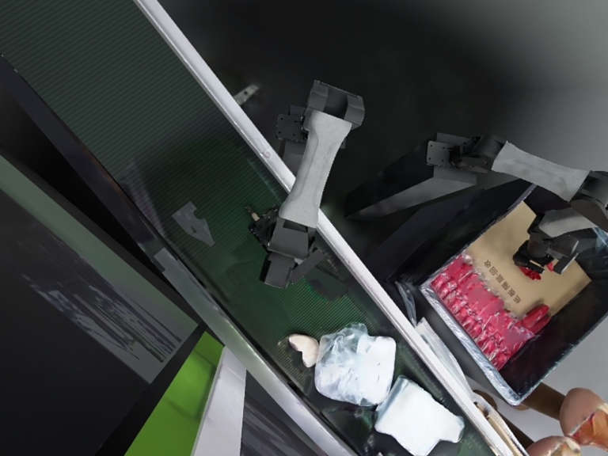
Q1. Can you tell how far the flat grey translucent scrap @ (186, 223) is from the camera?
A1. roughly 85.8 cm

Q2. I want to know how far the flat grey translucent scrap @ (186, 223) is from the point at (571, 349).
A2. roughly 126.2 cm

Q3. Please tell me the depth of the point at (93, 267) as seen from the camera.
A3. roughly 87.5 cm

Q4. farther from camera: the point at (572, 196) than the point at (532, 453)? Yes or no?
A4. no

